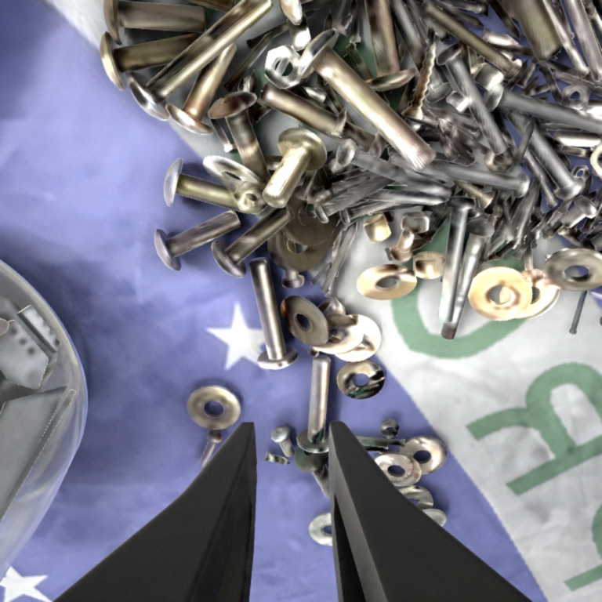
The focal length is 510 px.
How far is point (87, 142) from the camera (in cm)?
13.1
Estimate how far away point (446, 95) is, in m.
0.124
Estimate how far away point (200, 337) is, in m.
0.156
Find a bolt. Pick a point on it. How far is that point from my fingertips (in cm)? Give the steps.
Where the fingertips would meet: pixel (292, 443), depth ≈ 11.2 cm
Bolt: pixel (320, 371), depth ≈ 15.3 cm
Forward = object depth - fingertip depth = 15.3 - 11.2 = 4.1 cm
Right of the fingertips ≈ 0.8 cm
Down from the fingertips ≈ -1.0 cm
Total distance = sqrt(forward^2 + right^2 + down^2) = sqrt(4.1^2 + 0.8^2 + (-1.0)^2) = 4.3 cm
